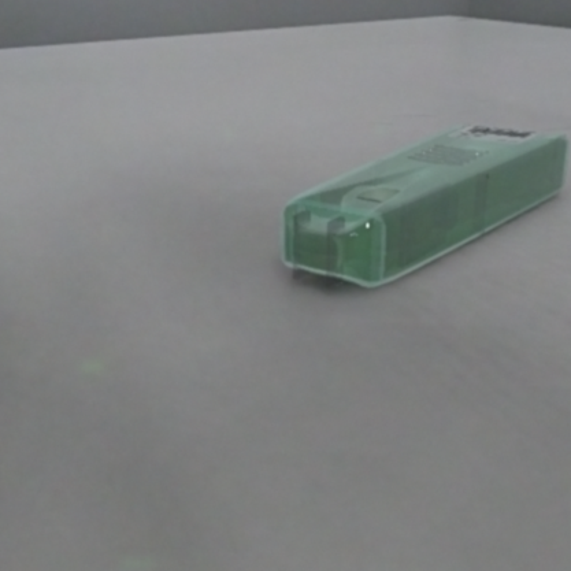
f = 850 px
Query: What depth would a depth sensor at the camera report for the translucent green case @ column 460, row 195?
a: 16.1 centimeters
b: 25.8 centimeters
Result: a
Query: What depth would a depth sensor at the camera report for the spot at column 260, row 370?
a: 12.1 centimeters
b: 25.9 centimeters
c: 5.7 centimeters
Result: a
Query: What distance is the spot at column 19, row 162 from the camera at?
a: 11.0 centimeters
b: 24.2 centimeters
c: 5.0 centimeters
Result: b
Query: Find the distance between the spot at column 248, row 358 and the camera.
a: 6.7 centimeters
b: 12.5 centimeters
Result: b
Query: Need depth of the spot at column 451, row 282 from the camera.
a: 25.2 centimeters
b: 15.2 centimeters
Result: b
